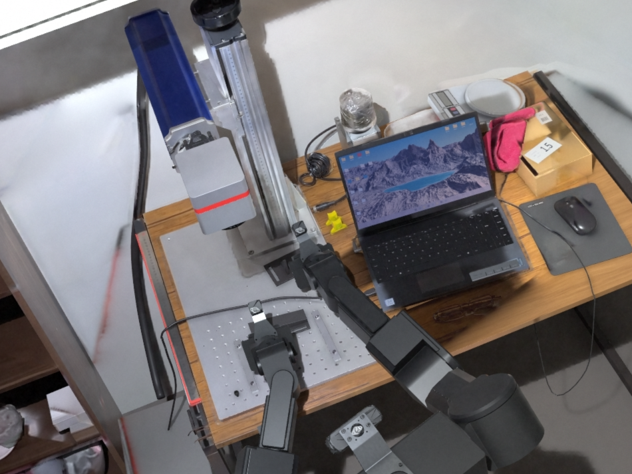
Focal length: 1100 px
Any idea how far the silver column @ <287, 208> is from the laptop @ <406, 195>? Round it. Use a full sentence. The silver column @ <287, 208> and the laptop @ <406, 195> sit about 1 ft from each other.
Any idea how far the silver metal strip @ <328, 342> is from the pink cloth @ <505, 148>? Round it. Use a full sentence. The distance separating the silver metal strip @ <328, 342> and the pink cloth @ <505, 148> is roughly 2 ft.
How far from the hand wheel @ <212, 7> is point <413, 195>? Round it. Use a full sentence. A straight line from point <413, 195> to the hand wheel @ <212, 7> would be 2 ft long.
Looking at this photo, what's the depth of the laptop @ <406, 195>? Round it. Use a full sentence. In this image, the depth of the laptop @ <406, 195> is roughly 8 ft.
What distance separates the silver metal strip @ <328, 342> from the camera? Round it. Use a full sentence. The camera sees the silver metal strip @ <328, 342> at a depth of 7 ft.
